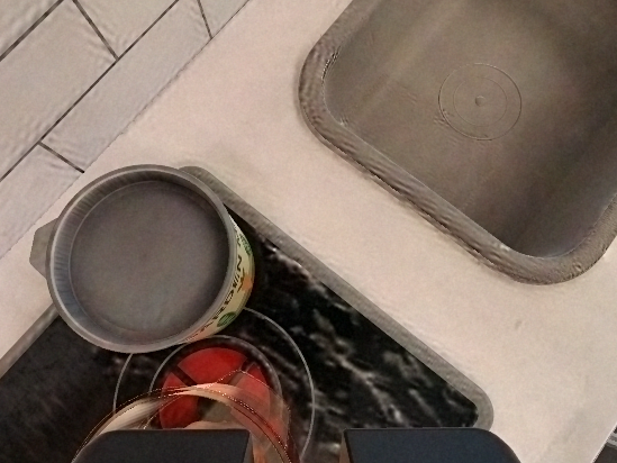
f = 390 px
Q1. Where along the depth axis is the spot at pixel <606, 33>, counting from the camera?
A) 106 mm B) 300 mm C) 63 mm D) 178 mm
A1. B

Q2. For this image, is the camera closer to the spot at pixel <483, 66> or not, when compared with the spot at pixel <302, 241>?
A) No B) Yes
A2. A

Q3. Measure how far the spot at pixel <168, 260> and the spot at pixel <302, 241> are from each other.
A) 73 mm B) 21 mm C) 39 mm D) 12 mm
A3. A

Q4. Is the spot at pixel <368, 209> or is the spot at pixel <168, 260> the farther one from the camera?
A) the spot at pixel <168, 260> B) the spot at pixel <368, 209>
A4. B

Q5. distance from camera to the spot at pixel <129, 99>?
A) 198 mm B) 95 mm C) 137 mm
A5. A

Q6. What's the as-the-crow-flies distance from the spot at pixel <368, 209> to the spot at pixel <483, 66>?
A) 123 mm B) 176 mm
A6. B

